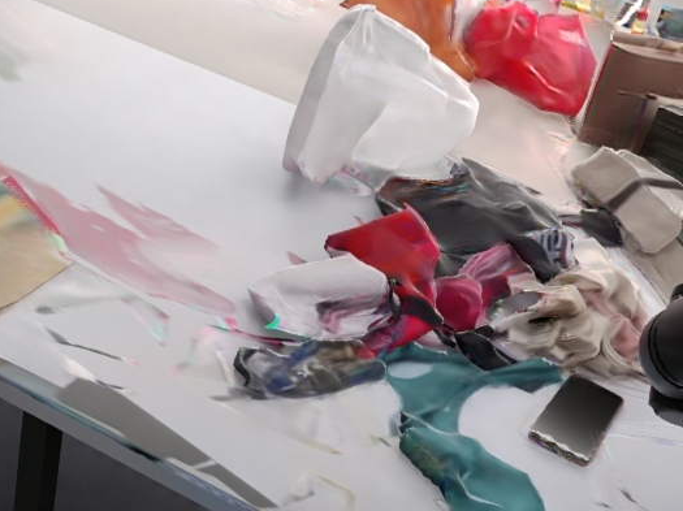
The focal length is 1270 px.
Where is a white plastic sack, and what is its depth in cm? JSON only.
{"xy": [342, 108], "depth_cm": 188.0}
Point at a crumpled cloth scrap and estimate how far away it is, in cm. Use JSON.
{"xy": [337, 356], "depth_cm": 161.8}
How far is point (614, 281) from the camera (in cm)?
179.0
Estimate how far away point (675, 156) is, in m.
2.178
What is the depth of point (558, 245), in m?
1.842
